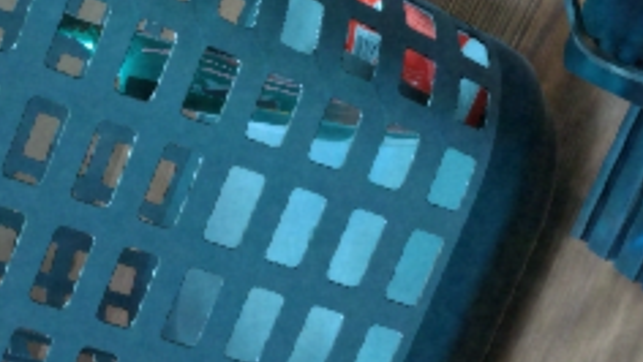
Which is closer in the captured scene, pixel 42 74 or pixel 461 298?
pixel 42 74

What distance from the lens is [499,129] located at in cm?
53.3

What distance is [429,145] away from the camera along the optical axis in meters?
0.52

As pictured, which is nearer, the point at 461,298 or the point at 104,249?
the point at 104,249

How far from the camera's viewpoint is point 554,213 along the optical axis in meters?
0.57

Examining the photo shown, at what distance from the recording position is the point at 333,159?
28.29 inches

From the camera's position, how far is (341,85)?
503 millimetres

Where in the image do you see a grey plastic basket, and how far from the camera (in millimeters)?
(339,276), 665 millimeters

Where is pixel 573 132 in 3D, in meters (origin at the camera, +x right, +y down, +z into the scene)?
(0.092, -0.018, 0.577)

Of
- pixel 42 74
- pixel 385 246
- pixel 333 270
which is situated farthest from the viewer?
pixel 333 270

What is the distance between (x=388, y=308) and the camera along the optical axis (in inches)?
20.85

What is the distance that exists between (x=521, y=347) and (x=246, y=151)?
132 millimetres

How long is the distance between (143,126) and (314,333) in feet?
0.69

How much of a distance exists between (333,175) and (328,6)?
5.4 cm

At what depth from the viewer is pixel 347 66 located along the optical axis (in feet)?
2.44

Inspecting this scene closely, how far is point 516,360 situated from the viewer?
0.56 m

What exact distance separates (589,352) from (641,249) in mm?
57

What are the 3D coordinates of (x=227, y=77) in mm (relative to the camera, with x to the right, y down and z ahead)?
(-33, -37, 560)
